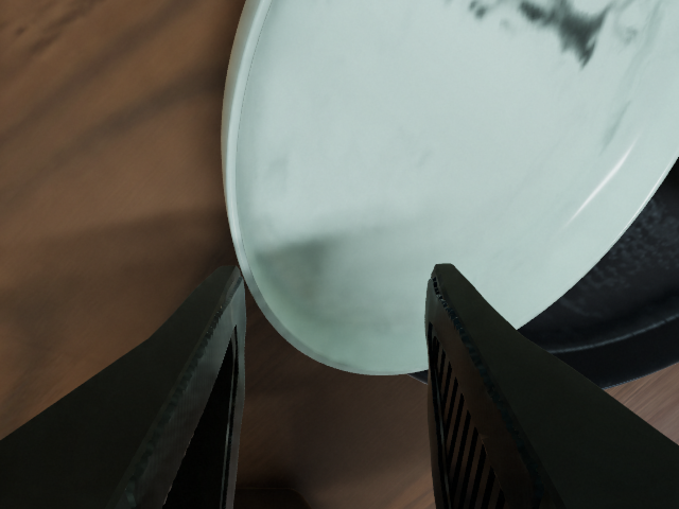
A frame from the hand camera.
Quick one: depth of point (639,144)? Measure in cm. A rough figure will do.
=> 26 cm.
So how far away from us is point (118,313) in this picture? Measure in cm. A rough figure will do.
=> 23 cm.
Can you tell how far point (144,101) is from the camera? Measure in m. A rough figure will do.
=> 0.19 m.
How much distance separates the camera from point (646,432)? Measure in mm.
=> 78 mm.
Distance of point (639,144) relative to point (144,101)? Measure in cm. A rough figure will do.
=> 18 cm.
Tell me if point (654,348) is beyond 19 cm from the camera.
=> Yes.
